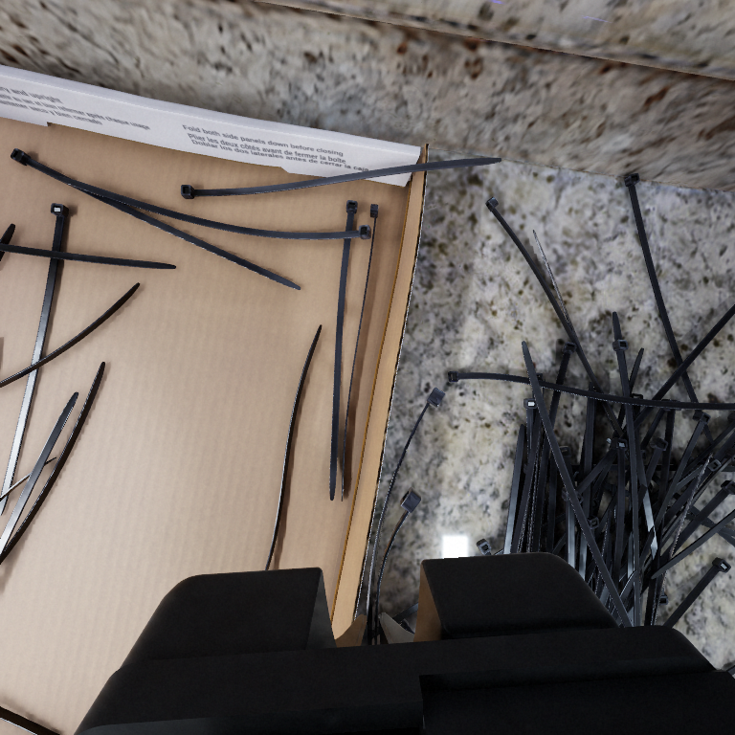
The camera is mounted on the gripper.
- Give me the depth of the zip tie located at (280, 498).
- about 21.8 centimetres
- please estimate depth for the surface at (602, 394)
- about 22.3 centimetres
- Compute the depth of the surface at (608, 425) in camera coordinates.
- about 24.2 centimetres
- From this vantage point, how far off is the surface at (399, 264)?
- about 22.5 centimetres
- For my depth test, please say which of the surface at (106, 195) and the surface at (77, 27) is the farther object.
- the surface at (106, 195)
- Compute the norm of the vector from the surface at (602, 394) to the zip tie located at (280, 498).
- about 22.1 centimetres
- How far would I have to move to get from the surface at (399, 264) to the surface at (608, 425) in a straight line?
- about 18.7 centimetres
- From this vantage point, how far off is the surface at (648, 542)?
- about 22.0 centimetres
